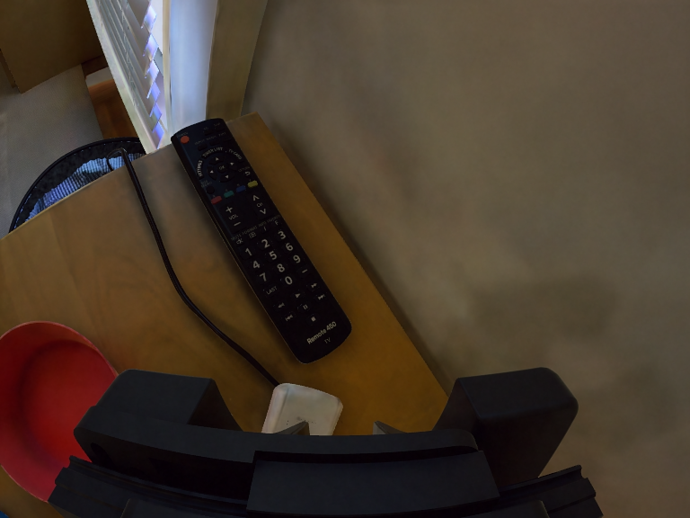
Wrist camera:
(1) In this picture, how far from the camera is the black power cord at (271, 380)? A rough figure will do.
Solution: 22 cm or so.
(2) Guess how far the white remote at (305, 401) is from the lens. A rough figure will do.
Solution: Depth: 20 cm.
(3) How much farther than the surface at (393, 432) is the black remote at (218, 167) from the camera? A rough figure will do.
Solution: by 13 cm
